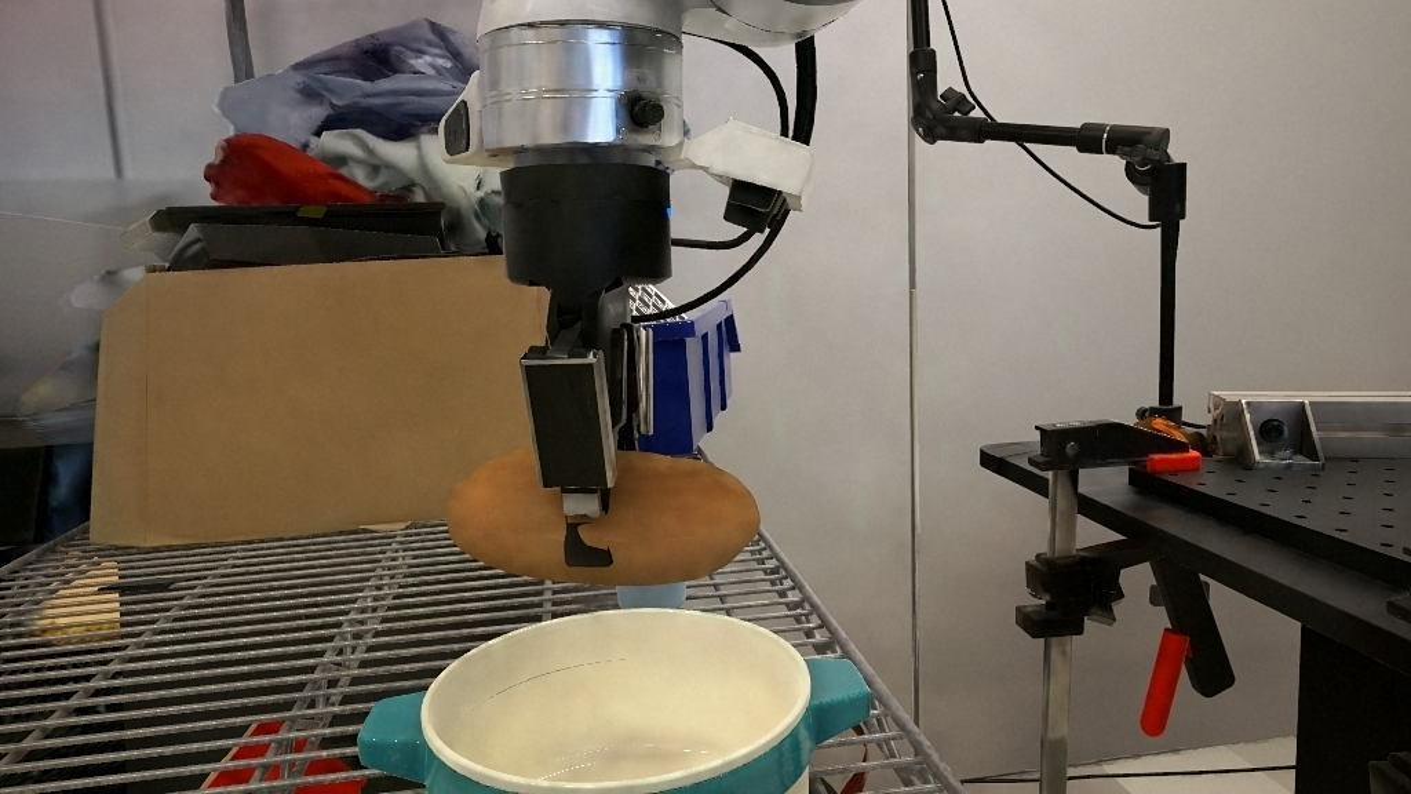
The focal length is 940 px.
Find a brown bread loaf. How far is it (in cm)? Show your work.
Pixel: (691, 542)
Endpoints: (445, 509), (760, 524)
Apparent span = √((760 − 445)² + (524 − 509)²) = 315 px
True span ≈ 14.5 cm
Distance from the camera = focal length × true span / apparent span = 940 × 14.5 / 315 = 43.3 cm
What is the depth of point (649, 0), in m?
0.382
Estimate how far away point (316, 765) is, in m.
0.692
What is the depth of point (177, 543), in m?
0.696
